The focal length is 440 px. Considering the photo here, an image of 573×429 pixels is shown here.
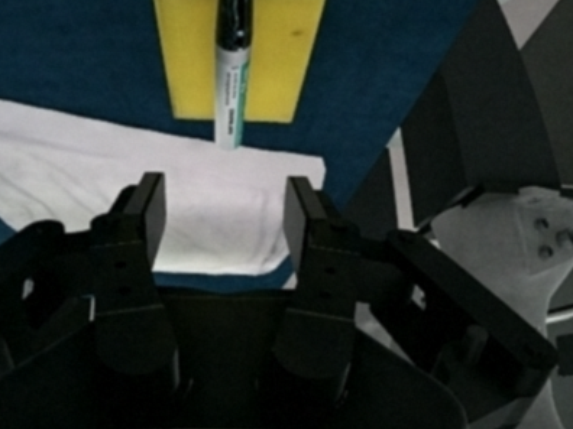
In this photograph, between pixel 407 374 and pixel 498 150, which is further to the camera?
pixel 498 150

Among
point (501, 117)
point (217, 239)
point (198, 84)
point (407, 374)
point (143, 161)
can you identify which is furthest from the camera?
point (217, 239)

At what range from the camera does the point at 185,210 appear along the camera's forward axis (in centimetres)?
45.1

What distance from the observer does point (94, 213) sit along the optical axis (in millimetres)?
456

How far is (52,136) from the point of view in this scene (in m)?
0.290

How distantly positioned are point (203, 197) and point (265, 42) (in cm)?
24.8

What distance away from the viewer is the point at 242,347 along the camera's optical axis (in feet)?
0.245

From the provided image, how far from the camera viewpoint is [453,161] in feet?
1.480

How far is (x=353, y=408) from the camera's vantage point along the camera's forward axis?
0.211 ft

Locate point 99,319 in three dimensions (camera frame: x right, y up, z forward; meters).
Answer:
(-0.030, -0.017, 0.064)

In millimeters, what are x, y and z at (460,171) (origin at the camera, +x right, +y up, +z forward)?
(185, 44, 436)

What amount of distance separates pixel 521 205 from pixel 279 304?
427mm

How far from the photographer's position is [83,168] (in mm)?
346

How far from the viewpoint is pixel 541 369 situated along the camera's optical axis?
7.2cm

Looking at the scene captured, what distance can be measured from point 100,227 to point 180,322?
0.140 ft

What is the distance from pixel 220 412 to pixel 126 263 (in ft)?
0.125

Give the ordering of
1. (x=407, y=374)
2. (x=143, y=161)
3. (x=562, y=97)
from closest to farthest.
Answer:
1. (x=407, y=374)
2. (x=143, y=161)
3. (x=562, y=97)

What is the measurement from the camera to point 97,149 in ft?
1.031

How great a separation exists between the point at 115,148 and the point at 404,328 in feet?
0.892

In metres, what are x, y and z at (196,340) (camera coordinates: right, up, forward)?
(-0.016, -0.023, 0.075)

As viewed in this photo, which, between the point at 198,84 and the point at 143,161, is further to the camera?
the point at 143,161

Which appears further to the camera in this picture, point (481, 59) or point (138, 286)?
point (481, 59)

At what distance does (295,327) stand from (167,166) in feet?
1.002
